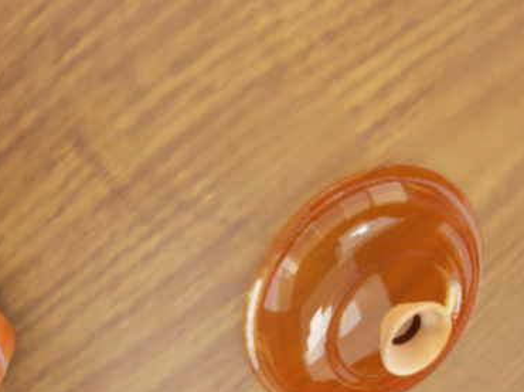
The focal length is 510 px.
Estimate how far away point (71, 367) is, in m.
0.13
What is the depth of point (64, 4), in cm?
9.6
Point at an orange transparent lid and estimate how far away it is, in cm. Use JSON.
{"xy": [313, 343], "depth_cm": 13.6}
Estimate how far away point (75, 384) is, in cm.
13.7
